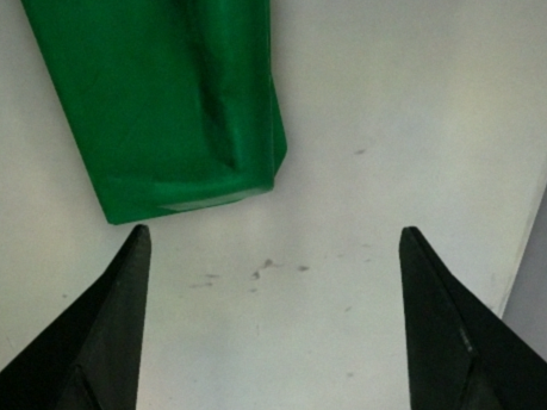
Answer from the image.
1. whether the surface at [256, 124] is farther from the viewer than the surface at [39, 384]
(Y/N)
Y
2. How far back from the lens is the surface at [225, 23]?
20.1 cm
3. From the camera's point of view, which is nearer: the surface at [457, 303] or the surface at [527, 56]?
the surface at [457, 303]
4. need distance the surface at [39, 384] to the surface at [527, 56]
31.4 cm
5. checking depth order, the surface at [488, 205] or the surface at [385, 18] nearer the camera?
the surface at [385, 18]
